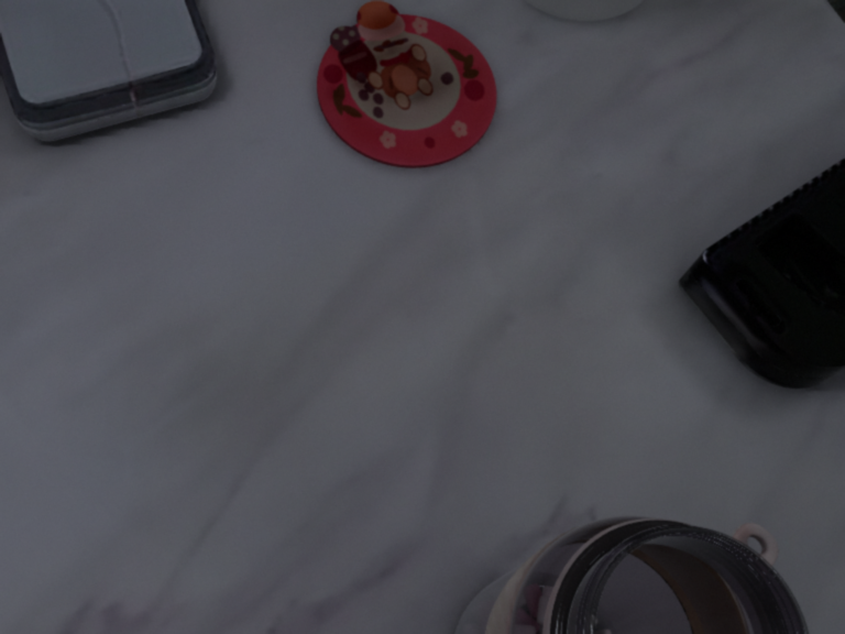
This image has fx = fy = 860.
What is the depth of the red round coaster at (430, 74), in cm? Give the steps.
True size ≈ 11.1 cm
Edge pixels: (321, 59), (490, 122)
Size in pixels = √((490 − 321)² + (122 − 59)²) = 180 px
Depth = focal length × true size ÷ size in pixels = 860 × 11.1 ÷ 180 = 53.0 cm
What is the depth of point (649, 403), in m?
0.466
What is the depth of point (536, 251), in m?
0.496
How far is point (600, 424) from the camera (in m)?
0.458
